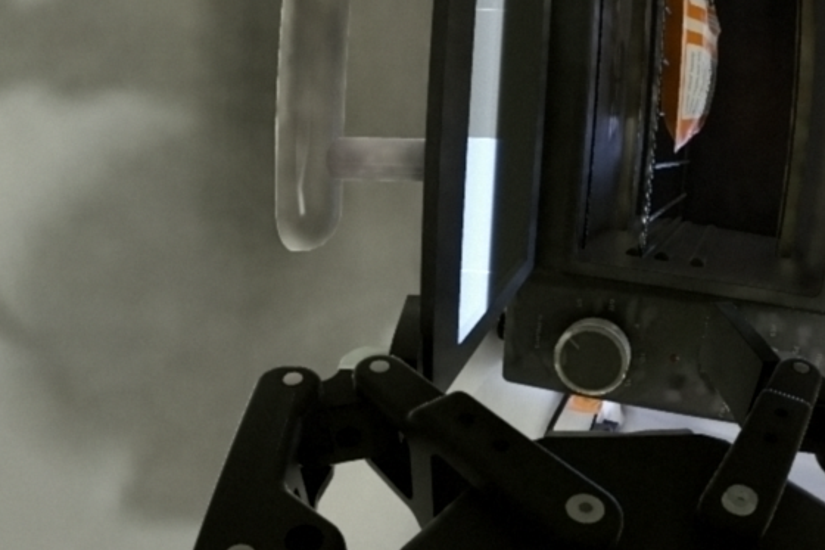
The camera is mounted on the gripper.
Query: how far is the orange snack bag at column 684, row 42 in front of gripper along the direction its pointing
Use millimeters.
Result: 126 mm
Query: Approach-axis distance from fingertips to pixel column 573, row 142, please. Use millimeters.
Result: 123 mm
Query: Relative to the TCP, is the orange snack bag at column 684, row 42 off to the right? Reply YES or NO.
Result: YES
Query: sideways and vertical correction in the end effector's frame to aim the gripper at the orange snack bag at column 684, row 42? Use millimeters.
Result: right by 78 mm, then up by 92 mm
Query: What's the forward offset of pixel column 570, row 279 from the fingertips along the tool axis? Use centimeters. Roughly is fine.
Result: 11 cm
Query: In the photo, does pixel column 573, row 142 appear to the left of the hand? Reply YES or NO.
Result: NO
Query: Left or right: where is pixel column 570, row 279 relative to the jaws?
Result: right
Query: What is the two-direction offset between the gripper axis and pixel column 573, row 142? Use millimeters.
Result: right by 20 mm, then up by 35 mm
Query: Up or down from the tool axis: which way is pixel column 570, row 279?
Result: down
